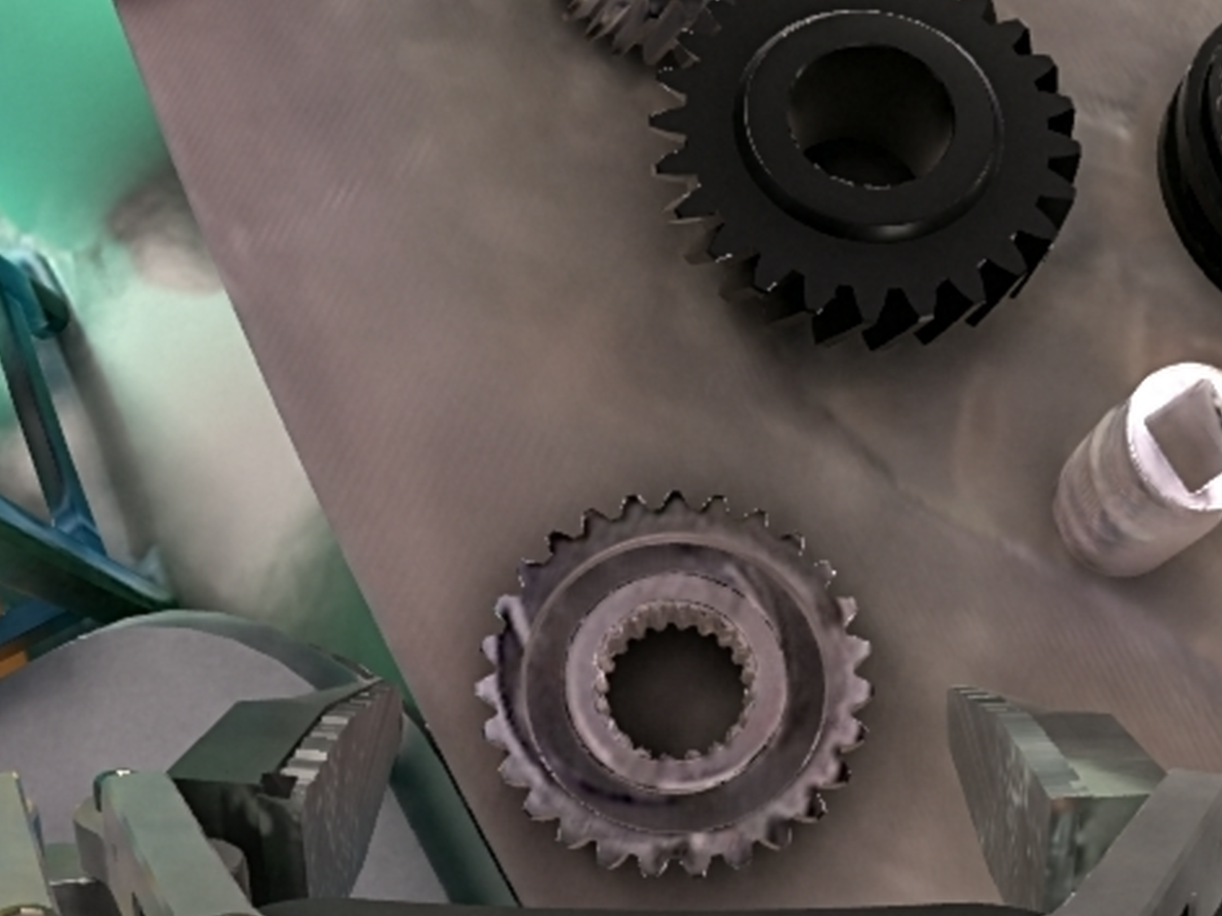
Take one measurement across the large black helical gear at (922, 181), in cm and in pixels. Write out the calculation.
True size: about 6.3 cm
Opposite edges: (695, 68), (1051, 246)
Apparent size = sqrt((1051 - 695)^2 + (246 - 68)^2) = 398 px
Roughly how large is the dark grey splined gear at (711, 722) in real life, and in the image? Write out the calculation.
True size: about 5.4 cm
Opposite edges: (547, 558), (811, 822)
Apparent size = sqrt((811 - 547)^2 + (822 - 558)^2) = 373 px
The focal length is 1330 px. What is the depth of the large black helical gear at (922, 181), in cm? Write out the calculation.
Distance from the camera = focal length * true size / apparent size = 1330 * 6.3 / 398 = 21.1 cm
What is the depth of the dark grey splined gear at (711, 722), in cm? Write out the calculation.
Distance from the camera = focal length * true size / apparent size = 1330 * 5.4 / 373 = 19.3 cm
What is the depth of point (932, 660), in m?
0.20
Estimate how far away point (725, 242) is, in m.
0.20
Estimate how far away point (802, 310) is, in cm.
19.7
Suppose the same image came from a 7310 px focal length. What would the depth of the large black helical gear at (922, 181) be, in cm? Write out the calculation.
Distance from the camera = focal length * true size / apparent size = 7310 * 6.3 / 398 = 115.7 cm
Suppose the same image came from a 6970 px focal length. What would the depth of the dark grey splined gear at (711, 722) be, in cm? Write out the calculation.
Distance from the camera = focal length * true size / apparent size = 6970 * 5.4 / 373 = 100.9 cm
